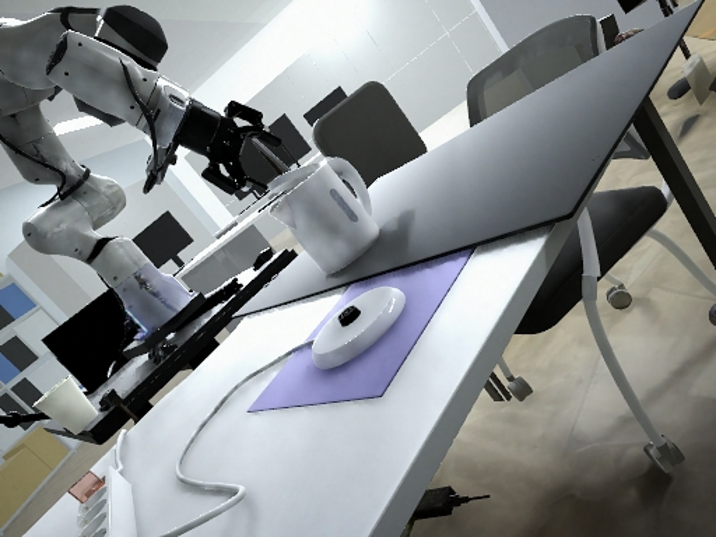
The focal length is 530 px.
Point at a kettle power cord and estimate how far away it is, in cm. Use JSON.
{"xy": [179, 530], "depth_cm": 40.7}
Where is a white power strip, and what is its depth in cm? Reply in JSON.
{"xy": [109, 512], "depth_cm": 55.6}
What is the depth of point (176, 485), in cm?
61.3
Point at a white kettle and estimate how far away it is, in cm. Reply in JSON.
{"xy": [333, 210], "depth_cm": 87.7}
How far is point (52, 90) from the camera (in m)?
1.094
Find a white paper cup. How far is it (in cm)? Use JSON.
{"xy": [63, 404], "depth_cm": 110.3}
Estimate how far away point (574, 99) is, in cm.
83.2
